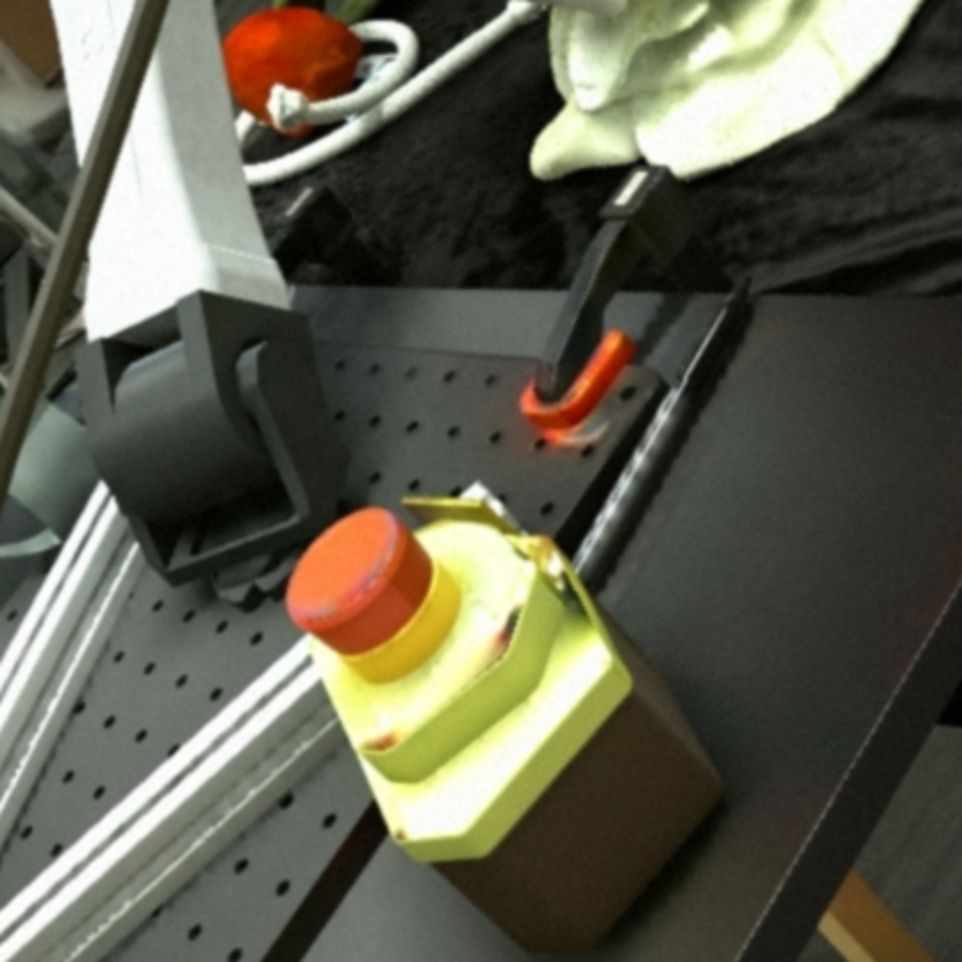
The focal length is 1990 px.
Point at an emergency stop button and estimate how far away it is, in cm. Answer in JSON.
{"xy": [455, 621], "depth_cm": 53.7}
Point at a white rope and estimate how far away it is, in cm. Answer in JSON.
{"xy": [382, 99], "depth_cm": 116.4}
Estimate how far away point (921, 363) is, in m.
0.612
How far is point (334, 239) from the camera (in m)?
0.893
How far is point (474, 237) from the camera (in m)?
1.000
